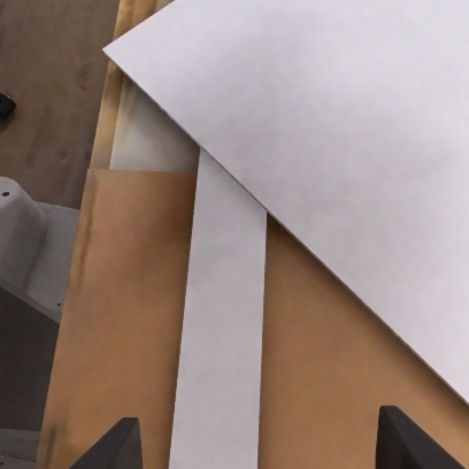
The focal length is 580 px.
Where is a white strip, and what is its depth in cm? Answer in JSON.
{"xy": [231, 435], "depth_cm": 15.9}
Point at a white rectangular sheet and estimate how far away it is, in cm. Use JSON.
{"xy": [444, 192], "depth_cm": 19.1}
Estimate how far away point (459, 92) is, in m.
0.21
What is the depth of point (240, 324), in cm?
17.2
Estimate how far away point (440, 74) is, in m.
0.21
